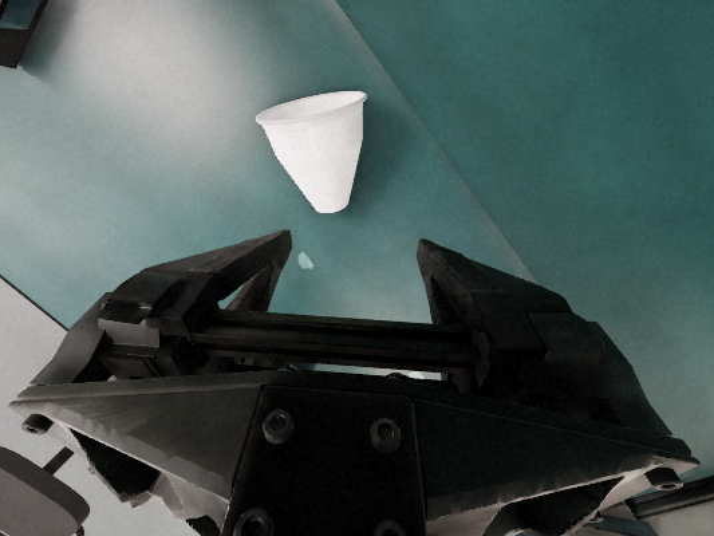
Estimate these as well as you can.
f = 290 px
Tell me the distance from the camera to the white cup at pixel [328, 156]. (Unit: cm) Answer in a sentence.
The range from the camera to the white cup at pixel [328, 156] is 19.9 centimetres.
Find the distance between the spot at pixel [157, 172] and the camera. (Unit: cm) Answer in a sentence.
By my estimate, the spot at pixel [157, 172] is 27.3 centimetres from the camera.
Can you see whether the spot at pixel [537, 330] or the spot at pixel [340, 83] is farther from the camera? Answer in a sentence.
Of the spot at pixel [537, 330] and the spot at pixel [340, 83], the more distant from the viewpoint is the spot at pixel [340, 83].
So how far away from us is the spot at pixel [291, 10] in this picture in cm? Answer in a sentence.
From where the picture was taken, the spot at pixel [291, 10] is about 21.9 centimetres away.
